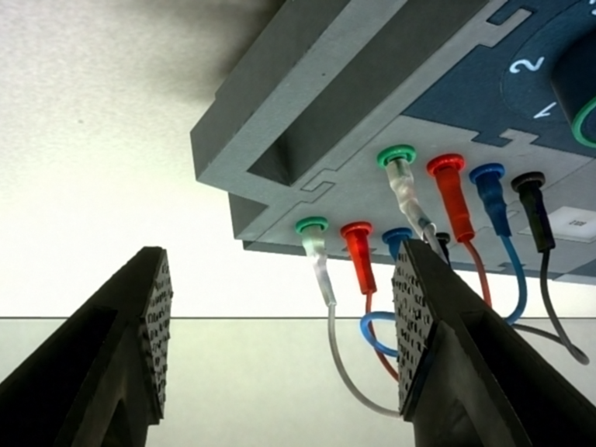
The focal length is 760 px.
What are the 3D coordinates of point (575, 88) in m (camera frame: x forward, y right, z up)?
(0.230, 0.082, 0.040)

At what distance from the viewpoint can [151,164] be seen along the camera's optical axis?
423 mm

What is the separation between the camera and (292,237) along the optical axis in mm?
328

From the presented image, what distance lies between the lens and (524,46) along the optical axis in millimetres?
229

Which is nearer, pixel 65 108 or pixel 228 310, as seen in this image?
pixel 65 108

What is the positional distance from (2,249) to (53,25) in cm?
22.1

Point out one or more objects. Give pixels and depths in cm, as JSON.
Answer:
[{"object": "black plug", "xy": [536, 223], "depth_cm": 30.1}, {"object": "white plug", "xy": [400, 166], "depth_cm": 26.9}, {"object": "red plug", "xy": [452, 209], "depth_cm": 27.6}, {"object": "blue plug", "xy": [488, 192], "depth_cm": 29.3}, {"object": "dark gray cable", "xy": [580, 356], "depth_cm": 28.7}, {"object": "blue cable", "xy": [520, 310], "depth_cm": 27.2}]

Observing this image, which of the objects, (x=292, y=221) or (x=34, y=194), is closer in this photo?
(x=292, y=221)

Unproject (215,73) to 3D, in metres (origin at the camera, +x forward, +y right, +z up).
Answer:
(0.358, -0.039, 0.071)

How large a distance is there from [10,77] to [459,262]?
233 mm

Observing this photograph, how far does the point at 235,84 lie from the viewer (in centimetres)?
25.0

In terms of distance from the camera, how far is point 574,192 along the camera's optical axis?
0.331 m

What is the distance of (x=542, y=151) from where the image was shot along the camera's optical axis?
0.959 feet

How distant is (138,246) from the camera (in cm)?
51.6

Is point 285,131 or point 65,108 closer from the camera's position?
point 285,131

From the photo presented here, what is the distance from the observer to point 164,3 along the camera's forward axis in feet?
1.020

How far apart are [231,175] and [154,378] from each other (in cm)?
15.8

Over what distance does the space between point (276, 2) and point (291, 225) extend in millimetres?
94
